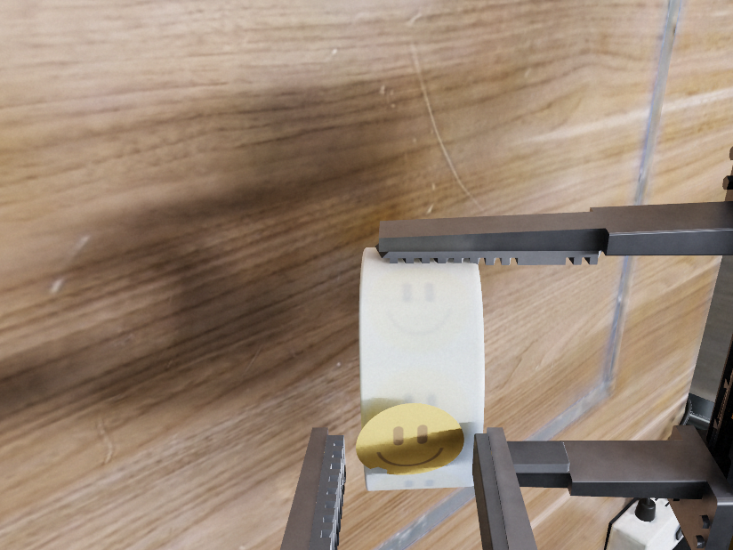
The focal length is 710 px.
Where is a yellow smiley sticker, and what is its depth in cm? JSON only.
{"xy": [383, 437], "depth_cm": 16.2}
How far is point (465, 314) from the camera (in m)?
0.166
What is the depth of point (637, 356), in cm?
66.9
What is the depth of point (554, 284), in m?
0.506
